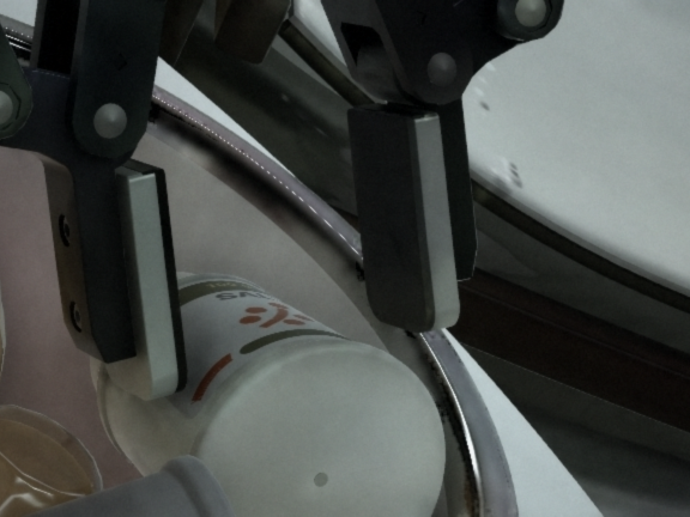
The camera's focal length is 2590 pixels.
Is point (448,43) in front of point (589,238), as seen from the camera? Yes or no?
Yes

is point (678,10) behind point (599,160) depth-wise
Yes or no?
Yes

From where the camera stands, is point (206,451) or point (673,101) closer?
Point (206,451)

